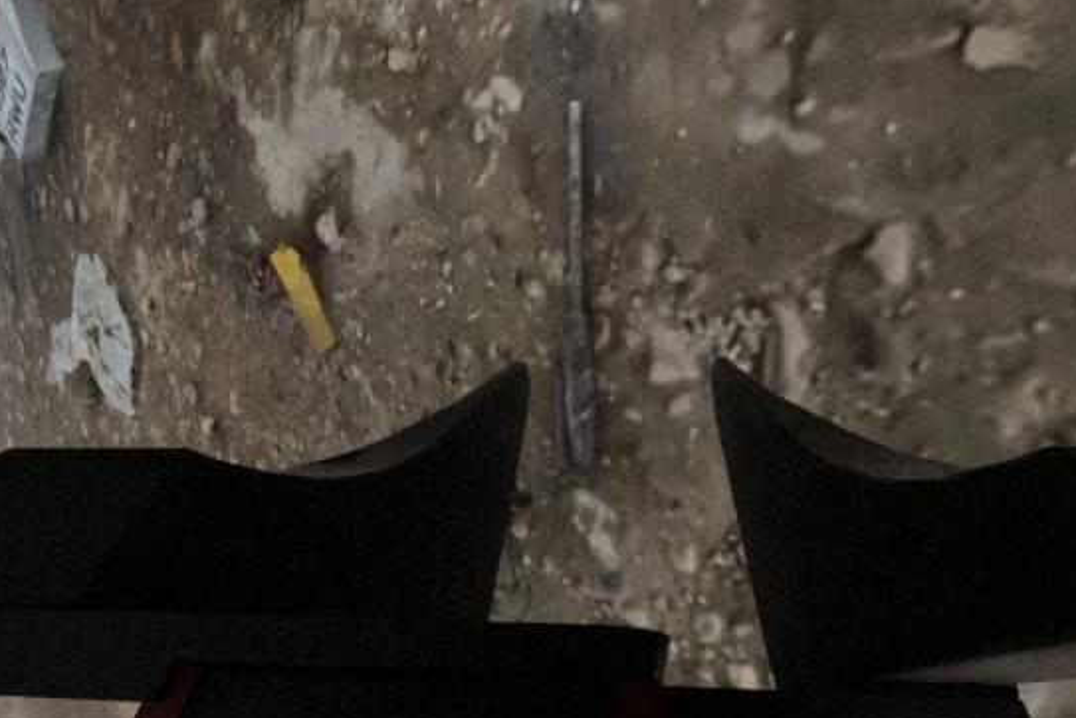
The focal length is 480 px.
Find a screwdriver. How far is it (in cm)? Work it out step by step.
Position in the image: (579, 451)
Endpoints: (576, 101), (576, 478)
Span in pixels = 478 - 101 = 377 px
Real span ≈ 24.8 cm
Distance from the camera = focal length × real span / span in pixels = 480 × 24.8 / 377 = 31.6 cm
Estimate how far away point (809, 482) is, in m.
0.076
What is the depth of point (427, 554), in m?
0.083
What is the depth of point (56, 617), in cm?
3.1
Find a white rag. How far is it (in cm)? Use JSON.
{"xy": [104, 338], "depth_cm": 70.1}
